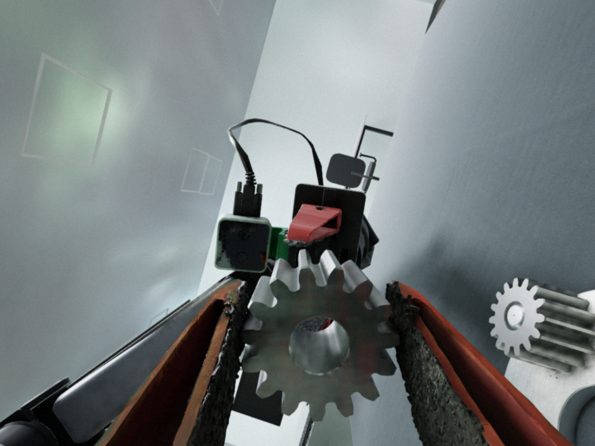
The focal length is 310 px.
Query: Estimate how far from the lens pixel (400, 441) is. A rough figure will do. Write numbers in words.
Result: thirty-two centimetres
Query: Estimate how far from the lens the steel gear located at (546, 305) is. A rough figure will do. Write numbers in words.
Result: fifteen centimetres
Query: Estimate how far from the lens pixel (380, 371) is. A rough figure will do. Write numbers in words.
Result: eight centimetres
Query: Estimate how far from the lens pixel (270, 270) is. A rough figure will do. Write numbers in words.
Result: fifty-six centimetres
